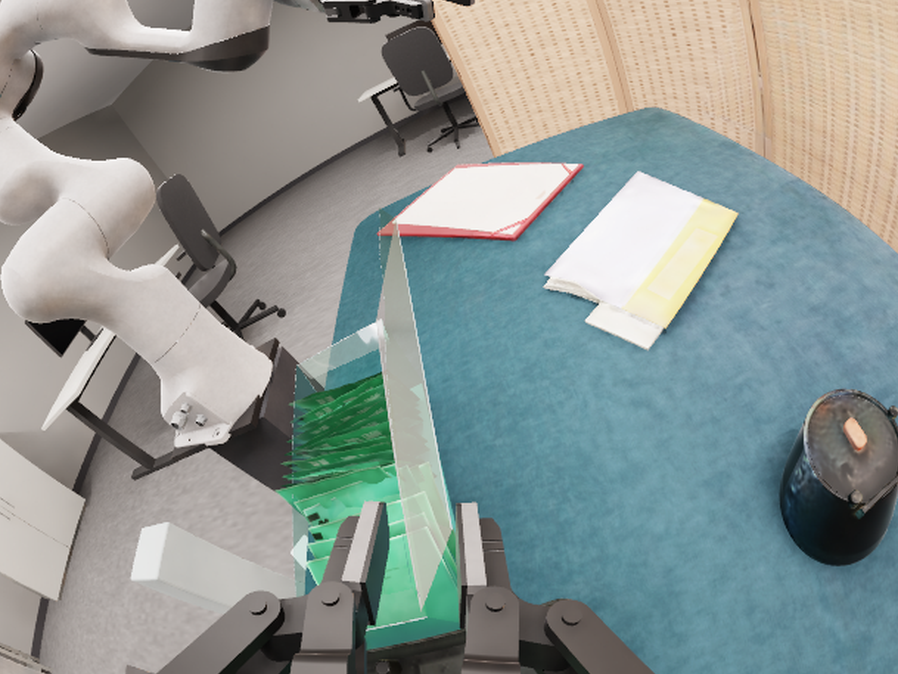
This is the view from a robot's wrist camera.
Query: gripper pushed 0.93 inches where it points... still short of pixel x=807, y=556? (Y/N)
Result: N
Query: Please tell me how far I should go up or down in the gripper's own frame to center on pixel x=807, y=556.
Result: down 2.8 inches
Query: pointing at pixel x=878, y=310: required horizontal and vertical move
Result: right 15.8 inches and up 2.7 inches
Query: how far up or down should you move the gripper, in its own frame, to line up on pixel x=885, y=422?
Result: up 0.6 inches
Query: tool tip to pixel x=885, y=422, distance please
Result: 11.1 inches
